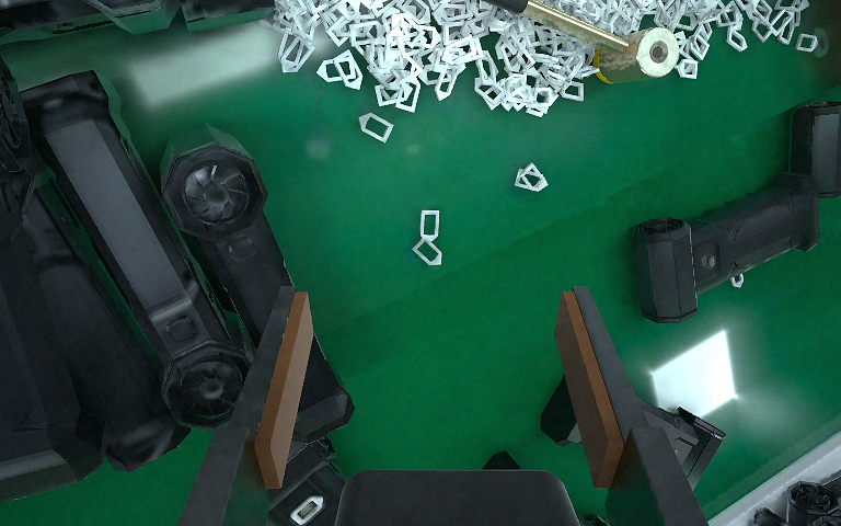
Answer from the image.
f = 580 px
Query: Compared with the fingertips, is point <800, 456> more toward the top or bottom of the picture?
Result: bottom
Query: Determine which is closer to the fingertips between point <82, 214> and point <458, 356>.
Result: point <82, 214>
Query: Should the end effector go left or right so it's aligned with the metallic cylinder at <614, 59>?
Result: right
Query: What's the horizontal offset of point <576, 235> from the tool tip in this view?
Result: right by 10.7 centimeters
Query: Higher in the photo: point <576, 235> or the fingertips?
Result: point <576, 235>
